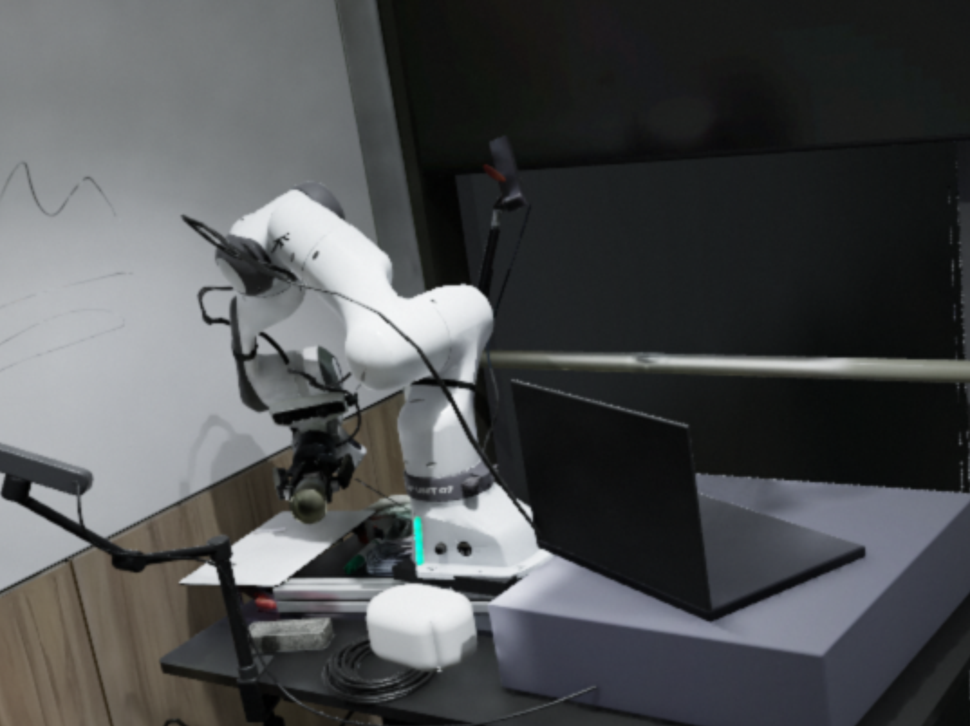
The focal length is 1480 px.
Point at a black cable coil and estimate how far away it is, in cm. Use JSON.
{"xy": [401, 688], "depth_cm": 194.4}
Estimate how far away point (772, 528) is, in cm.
187.4
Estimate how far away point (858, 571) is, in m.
1.74
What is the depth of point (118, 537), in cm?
260.2
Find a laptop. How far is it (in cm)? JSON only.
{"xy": [582, 463], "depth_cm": 183.2}
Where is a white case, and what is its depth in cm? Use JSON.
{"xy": [403, 622], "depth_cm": 192.7}
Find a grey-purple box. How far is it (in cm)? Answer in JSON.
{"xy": [752, 672], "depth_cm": 163.6}
